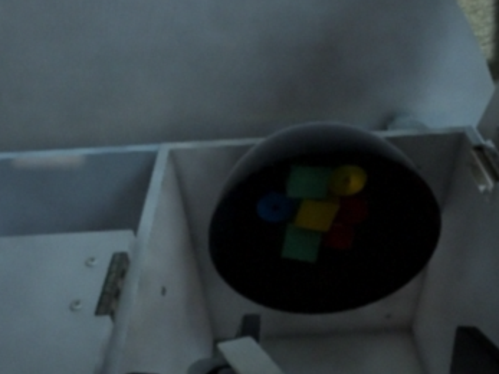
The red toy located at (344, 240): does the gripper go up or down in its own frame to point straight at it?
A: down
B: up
A
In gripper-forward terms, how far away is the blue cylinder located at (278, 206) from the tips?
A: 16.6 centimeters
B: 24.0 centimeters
B
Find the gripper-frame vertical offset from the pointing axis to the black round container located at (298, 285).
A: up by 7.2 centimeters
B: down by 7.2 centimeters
B
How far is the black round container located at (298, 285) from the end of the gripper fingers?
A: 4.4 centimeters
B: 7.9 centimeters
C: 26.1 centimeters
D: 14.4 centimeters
C
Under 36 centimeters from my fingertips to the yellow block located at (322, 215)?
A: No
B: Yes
B
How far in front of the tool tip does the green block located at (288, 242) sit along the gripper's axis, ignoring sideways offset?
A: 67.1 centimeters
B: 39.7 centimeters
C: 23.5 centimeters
C
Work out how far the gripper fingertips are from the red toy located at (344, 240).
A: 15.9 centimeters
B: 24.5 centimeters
B
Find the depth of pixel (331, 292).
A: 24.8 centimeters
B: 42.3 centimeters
B
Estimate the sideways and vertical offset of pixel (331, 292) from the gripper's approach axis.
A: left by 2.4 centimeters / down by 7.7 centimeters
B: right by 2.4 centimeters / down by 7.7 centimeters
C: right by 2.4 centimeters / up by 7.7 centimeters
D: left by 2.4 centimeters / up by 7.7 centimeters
B
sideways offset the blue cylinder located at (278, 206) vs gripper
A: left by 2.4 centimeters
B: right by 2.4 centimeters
A
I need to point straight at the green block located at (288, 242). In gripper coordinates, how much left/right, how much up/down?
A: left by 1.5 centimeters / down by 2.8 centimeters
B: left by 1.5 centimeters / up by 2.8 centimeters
A
